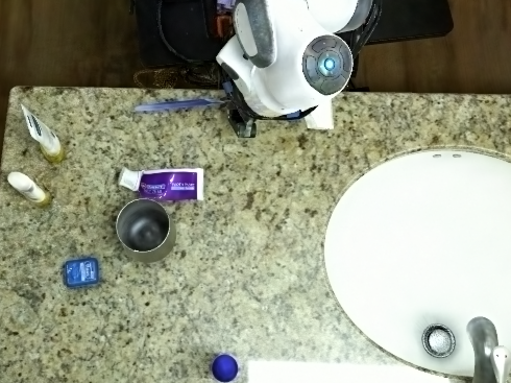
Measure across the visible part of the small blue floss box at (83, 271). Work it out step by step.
Physical size ~ 5.1 cm
Edge pixels: (65, 274), (98, 270)
Size in pixels = sqrt((98 - 65)**2 + (274 - 270)**2) = 33 px
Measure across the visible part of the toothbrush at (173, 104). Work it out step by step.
Physical size ~ 14.4 cm
Edge pixels: (133, 108), (220, 100)
Size in pixels = sqrt((220 - 133)**2 + (108 - 100)**2) = 87 px
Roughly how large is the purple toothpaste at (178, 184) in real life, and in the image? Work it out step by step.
Physical size ~ 10.7 cm
Edge pixels: (135, 184), (203, 184)
Size in pixels = 203 - 135 = 68 px
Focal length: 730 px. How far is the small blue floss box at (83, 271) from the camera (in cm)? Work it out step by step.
Distance from the camera = focal length * physical size / size in pixels = 730 * 5.1 / 33 = 112.8 cm
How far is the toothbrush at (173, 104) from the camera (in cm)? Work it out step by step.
Distance from the camera = focal length * physical size / size in pixels = 730 * 14.4 / 87 = 120.8 cm
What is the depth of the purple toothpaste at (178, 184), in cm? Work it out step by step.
Distance from the camera = focal length * physical size / size in pixels = 730 * 10.7 / 68 = 114.9 cm
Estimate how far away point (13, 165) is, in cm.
119.8
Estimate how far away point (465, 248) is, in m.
1.267
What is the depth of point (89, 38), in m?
2.200
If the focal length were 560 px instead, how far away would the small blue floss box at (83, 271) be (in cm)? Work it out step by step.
Distance from the camera = focal length * physical size / size in pixels = 560 * 5.1 / 33 = 86.5 cm
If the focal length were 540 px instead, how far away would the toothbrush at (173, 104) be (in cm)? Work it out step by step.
Distance from the camera = focal length * physical size / size in pixels = 540 * 14.4 / 87 = 89.4 cm
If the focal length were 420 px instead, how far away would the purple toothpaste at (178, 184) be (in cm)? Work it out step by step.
Distance from the camera = focal length * physical size / size in pixels = 420 * 10.7 / 68 = 66.1 cm
